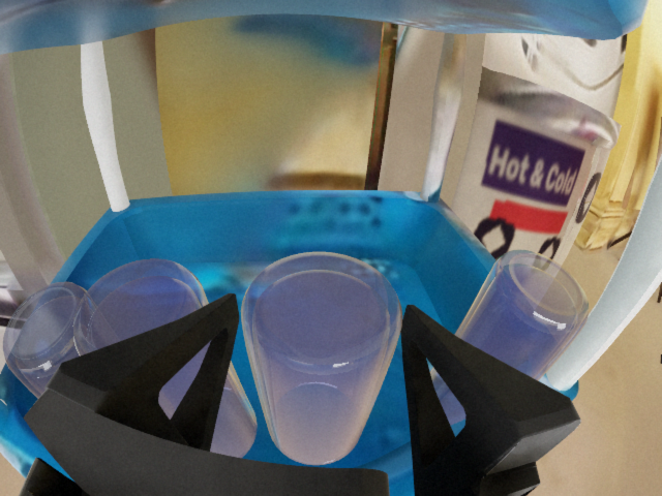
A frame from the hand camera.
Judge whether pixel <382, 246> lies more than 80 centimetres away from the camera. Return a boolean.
False

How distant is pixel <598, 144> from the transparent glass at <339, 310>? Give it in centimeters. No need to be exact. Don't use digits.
Forty-one centimetres.

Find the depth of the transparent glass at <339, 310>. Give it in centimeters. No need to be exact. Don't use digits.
Ten centimetres.

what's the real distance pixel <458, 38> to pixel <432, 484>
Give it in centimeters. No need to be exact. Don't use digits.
Thirty-four centimetres.

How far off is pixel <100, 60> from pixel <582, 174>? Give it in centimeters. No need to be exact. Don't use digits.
Fifty-nine centimetres.

